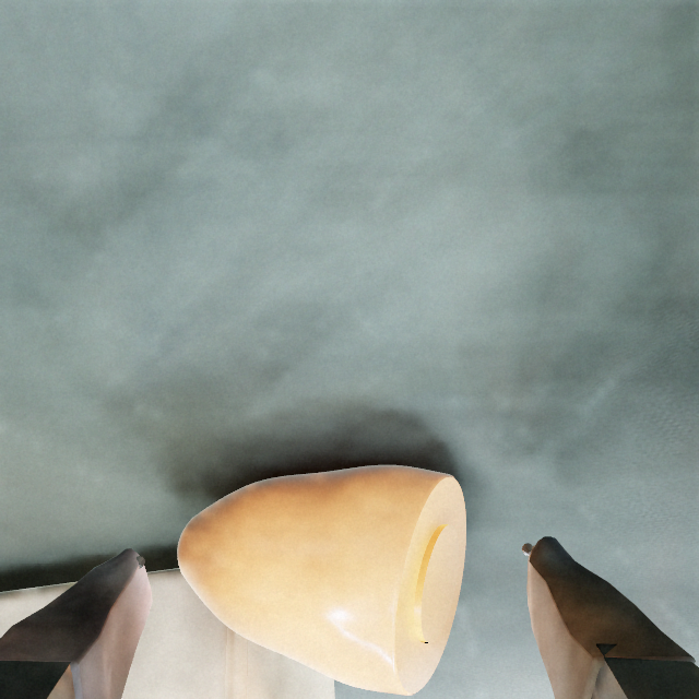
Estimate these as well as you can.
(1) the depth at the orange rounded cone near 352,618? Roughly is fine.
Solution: About 12 centimeters
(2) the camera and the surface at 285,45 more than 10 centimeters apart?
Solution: No
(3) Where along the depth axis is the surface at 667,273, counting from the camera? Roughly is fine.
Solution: About 10 centimeters
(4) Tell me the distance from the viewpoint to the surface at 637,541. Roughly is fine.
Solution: About 17 centimeters
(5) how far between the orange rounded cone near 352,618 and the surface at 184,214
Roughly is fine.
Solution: About 6 centimeters
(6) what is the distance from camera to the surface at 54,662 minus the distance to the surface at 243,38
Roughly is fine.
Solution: About 3 centimeters
